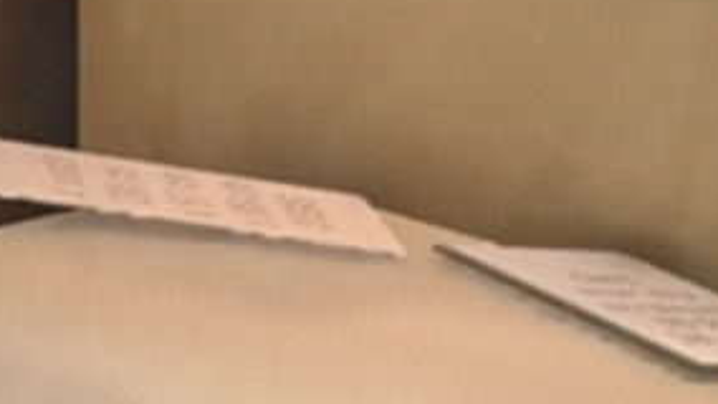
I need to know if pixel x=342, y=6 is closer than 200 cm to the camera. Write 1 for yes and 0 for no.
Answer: 1
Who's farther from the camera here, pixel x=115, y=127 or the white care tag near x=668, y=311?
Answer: pixel x=115, y=127
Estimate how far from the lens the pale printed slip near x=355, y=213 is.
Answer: 78.8 cm
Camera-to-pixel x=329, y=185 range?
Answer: 84.1 cm
